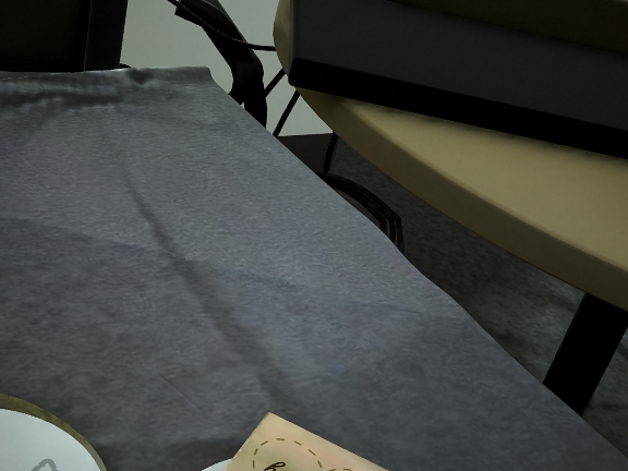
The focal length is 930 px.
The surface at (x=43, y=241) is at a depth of 43.8 cm.
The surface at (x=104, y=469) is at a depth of 31.2 cm.
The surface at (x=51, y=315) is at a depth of 39.3 cm.
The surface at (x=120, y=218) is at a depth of 47.2 cm.
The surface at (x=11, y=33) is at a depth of 123.6 cm.
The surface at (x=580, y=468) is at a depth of 39.3 cm.
